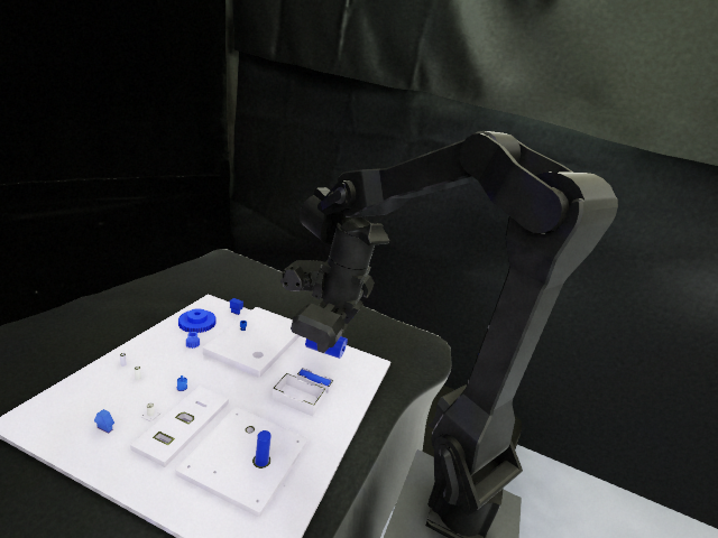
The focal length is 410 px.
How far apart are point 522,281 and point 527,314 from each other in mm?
28

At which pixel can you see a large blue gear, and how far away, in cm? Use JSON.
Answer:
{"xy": [194, 319], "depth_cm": 69.1}

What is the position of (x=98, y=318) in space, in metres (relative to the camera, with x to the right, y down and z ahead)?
(-0.444, 0.085, 0.691)

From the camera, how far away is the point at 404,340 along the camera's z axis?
78.8 centimetres

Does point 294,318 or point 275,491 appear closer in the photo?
point 275,491

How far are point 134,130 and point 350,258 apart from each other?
994 mm

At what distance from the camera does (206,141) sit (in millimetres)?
1392

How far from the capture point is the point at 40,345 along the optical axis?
0.611 meters

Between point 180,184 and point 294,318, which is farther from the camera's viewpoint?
point 180,184

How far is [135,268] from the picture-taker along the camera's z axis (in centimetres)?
133.3

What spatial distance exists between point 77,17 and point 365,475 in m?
1.224

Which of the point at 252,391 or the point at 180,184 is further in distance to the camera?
the point at 180,184

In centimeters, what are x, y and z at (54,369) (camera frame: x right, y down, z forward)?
(-43.0, 14.2, 57.3)

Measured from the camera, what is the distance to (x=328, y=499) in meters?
0.466

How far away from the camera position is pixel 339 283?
1.813 feet

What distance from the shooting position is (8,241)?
100.9 centimetres

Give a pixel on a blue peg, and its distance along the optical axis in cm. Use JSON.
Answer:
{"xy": [264, 442], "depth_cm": 45.7}

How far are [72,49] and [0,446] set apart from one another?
3.204 ft

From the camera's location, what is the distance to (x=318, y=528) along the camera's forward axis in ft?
1.426
